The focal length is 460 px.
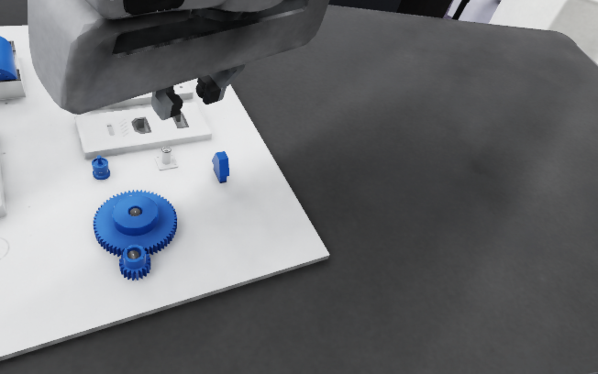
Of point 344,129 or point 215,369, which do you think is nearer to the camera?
point 215,369

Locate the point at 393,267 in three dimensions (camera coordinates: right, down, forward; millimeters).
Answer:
(85, 72, 411)

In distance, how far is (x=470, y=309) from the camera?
398mm

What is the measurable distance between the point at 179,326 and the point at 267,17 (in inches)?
8.88

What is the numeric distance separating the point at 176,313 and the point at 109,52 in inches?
7.51

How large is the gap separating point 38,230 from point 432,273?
32.9cm

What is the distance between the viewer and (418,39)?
28.25 inches

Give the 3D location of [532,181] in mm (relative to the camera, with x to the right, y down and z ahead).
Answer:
(274, -6, 537)

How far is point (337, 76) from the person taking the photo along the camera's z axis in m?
0.599

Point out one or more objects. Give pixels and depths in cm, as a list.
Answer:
- large blue disc gear (119,224): 34.9 cm
- small blue block (217,159): 41.0 cm

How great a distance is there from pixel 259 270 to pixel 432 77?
419 mm

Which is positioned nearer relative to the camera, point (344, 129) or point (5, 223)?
point (5, 223)

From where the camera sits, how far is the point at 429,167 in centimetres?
51.6

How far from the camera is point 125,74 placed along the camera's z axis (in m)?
0.262

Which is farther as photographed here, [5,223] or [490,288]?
[490,288]

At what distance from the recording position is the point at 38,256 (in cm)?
34.0

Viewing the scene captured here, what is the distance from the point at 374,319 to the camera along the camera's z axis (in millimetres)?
371

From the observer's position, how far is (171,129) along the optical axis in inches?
17.55
